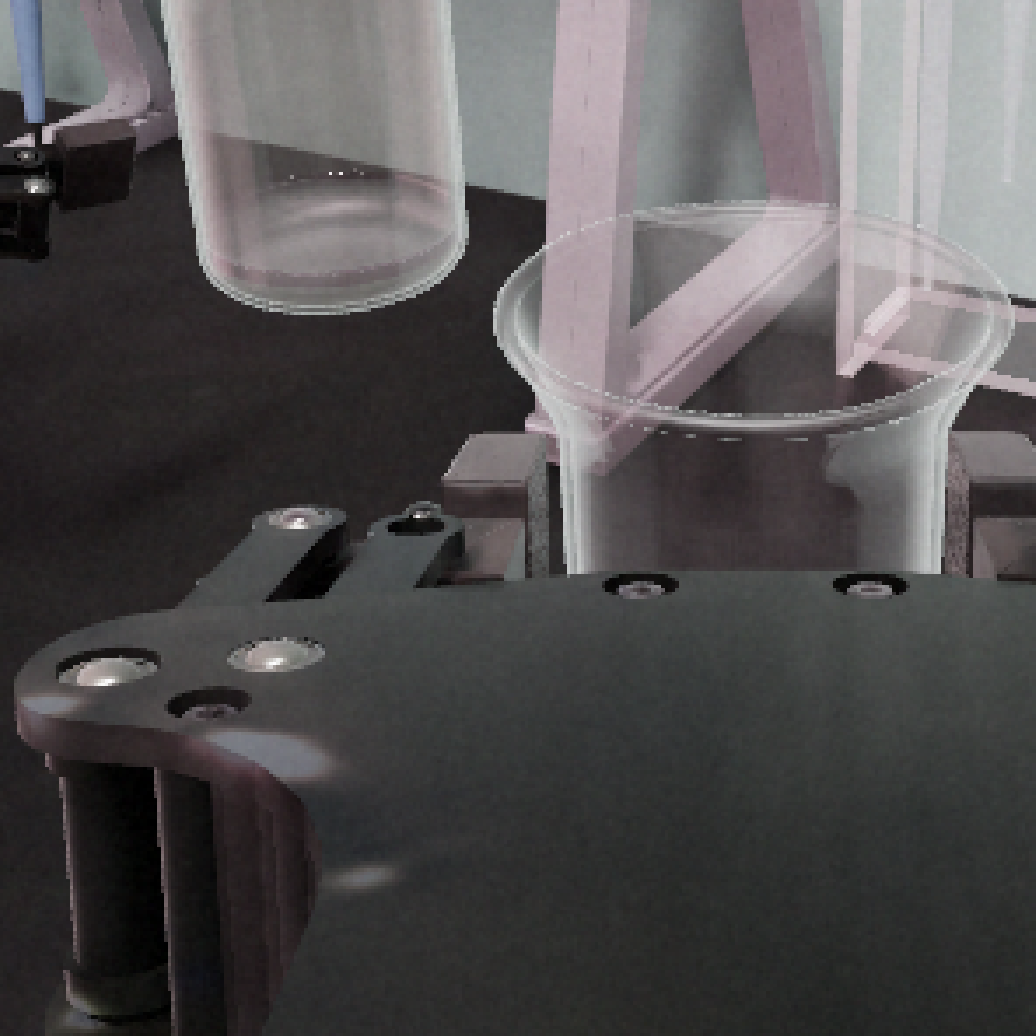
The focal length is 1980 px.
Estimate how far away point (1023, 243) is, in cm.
63.4
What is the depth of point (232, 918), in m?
0.112
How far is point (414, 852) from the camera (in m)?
0.097
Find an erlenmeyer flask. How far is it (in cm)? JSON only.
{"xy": [701, 365], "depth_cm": 19.5}
